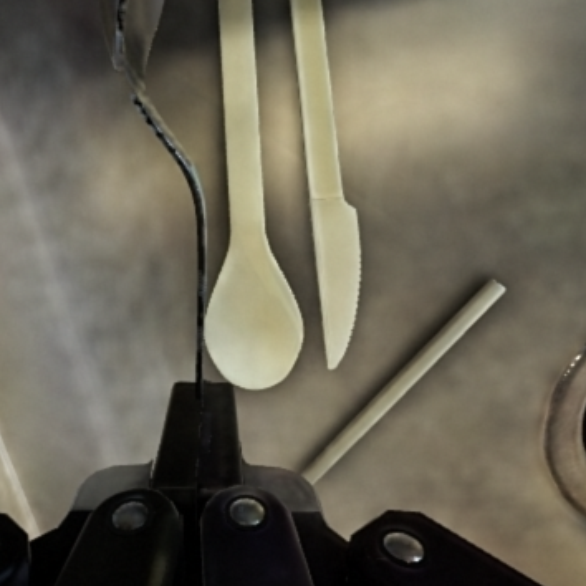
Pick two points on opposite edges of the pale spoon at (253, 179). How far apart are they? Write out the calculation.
Physical span ≈ 13.0 cm
Endpoints: (253, 15), (253, 389)
Apparent span = 389 − 15 = 374 px
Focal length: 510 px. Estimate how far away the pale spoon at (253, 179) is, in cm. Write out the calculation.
Depth = focal length × physical span / apparent span = 510 × 13.0 / 374 = 17.7 cm
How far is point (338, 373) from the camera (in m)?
0.201
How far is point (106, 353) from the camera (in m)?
0.201
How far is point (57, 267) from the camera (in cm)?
19.1
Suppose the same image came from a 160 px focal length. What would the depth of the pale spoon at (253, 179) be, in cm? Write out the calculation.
Depth = focal length × physical span / apparent span = 160 × 13.0 / 374 = 5.6 cm
